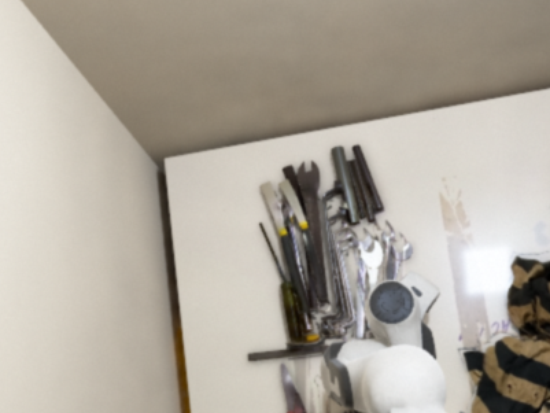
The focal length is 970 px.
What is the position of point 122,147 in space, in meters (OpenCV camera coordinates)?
(-0.284, -0.110, 1.811)

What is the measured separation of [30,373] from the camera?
1.180 m

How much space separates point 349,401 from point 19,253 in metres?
0.491

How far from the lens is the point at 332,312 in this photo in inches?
73.09

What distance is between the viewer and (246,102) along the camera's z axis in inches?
71.67

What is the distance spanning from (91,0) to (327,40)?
1.365 feet

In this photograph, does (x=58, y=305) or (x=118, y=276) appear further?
(x=118, y=276)

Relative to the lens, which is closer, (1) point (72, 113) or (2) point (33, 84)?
(2) point (33, 84)

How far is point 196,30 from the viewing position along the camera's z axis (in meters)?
1.535

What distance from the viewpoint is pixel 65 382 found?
1.293 metres

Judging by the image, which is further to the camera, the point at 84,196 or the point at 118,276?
the point at 118,276

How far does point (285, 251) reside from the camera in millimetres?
1877

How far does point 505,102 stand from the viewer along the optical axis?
1924 mm

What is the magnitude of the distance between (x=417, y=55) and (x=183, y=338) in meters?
0.698

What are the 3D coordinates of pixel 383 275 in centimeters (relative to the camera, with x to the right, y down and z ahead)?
(20.8, 13.2, 186.2)

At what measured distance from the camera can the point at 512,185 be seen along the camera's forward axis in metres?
1.874

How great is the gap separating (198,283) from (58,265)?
591 millimetres
